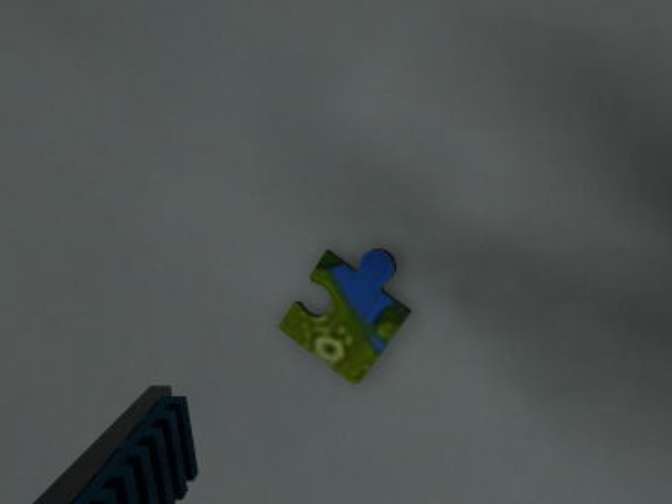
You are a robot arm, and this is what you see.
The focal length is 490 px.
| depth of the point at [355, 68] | 7.1 inches |
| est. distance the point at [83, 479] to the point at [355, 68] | 5.9 inches |
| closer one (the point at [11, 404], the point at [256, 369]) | the point at [256, 369] |
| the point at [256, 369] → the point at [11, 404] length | 5.8 inches |
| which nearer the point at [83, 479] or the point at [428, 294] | the point at [83, 479] |
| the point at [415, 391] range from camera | 7.9 inches |
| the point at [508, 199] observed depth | 6.6 inches |
